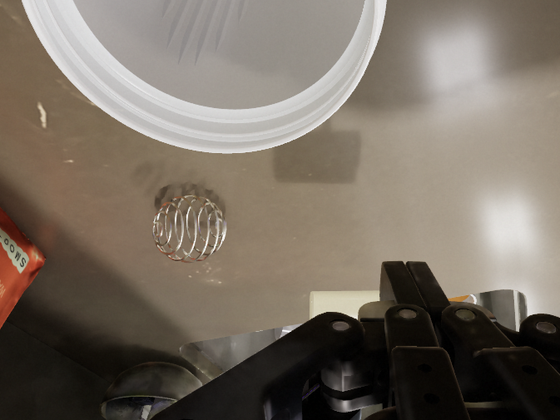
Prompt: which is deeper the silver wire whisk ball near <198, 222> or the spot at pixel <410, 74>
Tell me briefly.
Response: Looks like the silver wire whisk ball near <198, 222>.

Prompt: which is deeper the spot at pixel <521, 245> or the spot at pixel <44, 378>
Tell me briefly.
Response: Looks like the spot at pixel <44, 378>.

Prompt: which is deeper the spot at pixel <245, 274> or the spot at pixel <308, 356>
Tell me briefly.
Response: Looks like the spot at pixel <245, 274>.

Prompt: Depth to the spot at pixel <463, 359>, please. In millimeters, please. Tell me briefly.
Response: 107 mm.

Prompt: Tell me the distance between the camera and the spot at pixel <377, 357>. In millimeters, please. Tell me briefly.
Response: It's about 113 mm away.

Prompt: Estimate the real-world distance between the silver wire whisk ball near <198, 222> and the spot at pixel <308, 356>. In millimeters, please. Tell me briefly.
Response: About 277 mm apart.

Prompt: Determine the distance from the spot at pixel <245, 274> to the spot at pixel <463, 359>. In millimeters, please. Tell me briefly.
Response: Somewhere around 336 mm.

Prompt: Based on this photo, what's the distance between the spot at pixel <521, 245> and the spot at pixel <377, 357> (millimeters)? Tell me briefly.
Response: Around 327 mm.

